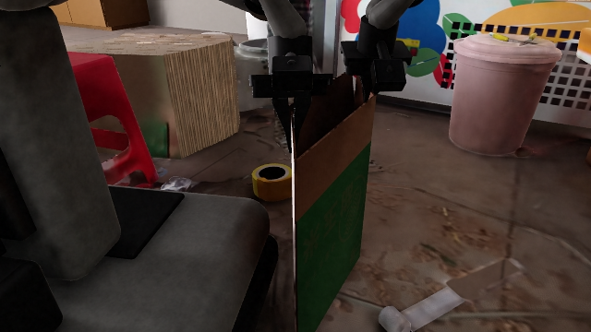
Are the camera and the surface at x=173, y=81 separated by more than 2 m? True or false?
False.
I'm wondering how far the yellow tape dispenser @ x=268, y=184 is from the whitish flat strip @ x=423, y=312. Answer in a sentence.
The straight-line distance between the whitish flat strip @ x=423, y=312 and the yellow tape dispenser @ x=268, y=184 is 0.452 m.
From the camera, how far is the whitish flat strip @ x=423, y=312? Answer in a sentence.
The distance from the camera to the whitish flat strip @ x=423, y=312 is 0.634 m.
